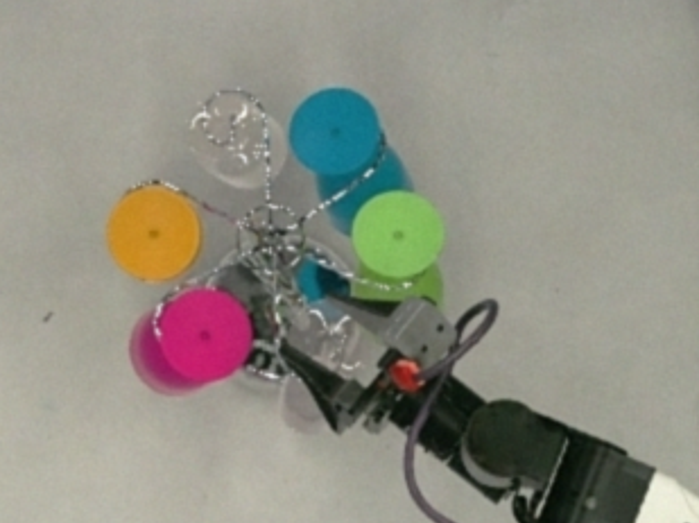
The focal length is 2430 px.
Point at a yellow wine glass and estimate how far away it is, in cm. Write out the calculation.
Position in the image: (139, 223)
Endpoints: (156, 188), (156, 283)
Apparent size = 283 − 188 = 95 px
Real size ≈ 7.7 cm
Distance from the camera = focal length × real size ÷ apparent size = 2430 × 7.7 ÷ 95 = 197.0 cm
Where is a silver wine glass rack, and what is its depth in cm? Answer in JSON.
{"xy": [277, 299], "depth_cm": 199.7}
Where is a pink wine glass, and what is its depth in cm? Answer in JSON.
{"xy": [186, 356], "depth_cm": 197.0}
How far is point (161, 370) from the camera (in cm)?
205.9
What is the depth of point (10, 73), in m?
2.36
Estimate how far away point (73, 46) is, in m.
2.37
